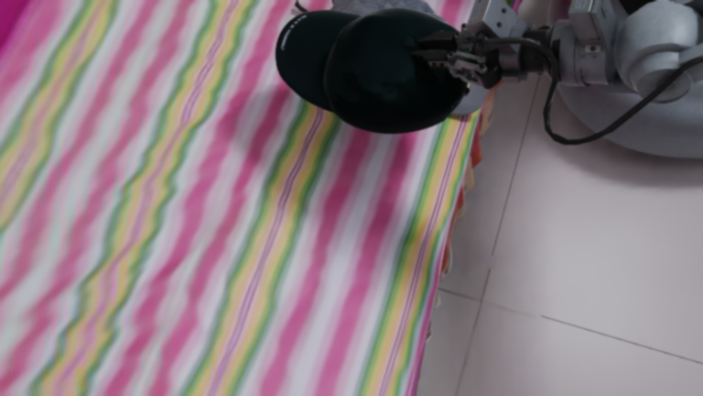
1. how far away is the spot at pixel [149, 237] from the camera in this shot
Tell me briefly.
111 cm, roughly.
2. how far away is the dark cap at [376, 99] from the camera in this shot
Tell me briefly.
95 cm, roughly.
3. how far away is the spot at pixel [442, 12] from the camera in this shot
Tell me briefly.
129 cm, roughly.
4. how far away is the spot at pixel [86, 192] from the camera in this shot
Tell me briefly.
115 cm, roughly.
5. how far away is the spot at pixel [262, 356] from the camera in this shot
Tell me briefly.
104 cm, roughly.
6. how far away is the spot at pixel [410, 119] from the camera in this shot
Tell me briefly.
97 cm, roughly.
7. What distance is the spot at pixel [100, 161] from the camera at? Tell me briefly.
Maybe 117 cm.
